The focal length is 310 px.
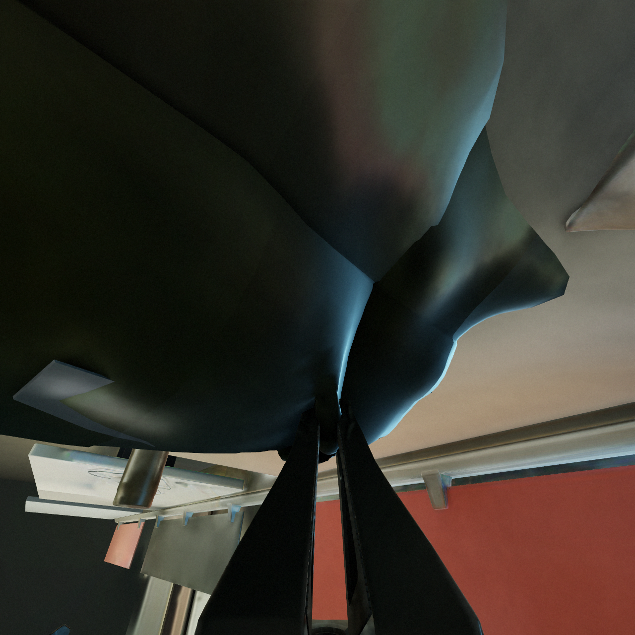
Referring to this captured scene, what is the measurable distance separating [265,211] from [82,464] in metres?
1.379

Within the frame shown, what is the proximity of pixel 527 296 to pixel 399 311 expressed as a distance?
110mm

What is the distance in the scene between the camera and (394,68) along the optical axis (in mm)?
73

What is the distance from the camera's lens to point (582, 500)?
0.539 meters

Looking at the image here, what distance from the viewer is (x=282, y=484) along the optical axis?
83mm

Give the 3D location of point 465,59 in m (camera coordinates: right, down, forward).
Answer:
(0.041, -0.071, 0.086)

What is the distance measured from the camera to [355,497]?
0.079 m

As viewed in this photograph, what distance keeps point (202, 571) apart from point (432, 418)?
156.4cm

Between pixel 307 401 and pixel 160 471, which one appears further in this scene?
pixel 160 471

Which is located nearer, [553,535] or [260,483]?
[553,535]

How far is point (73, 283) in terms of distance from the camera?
0.051 m

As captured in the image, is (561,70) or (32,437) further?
(561,70)

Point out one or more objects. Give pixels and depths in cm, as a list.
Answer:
- metallic flask (138, 494): 60.8 cm

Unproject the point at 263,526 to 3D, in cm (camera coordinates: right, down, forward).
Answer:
(-1.2, 4.8, 7.2)

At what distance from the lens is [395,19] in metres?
0.067

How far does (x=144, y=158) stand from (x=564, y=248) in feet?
1.066

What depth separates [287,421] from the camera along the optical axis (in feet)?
0.364

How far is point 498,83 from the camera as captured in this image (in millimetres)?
177
